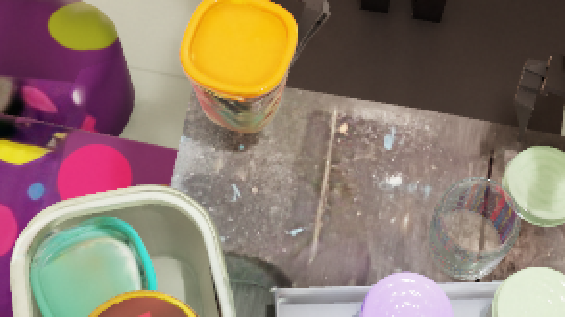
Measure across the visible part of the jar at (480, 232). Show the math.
True size ≈ 8.9 cm
Endpoints: (434, 209), (510, 247)
Apparent size = sqrt((510 - 434)^2 + (247 - 209)^2) = 85 px
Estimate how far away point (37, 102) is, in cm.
194.1
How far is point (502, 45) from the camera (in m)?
1.965
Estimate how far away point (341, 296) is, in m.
1.263
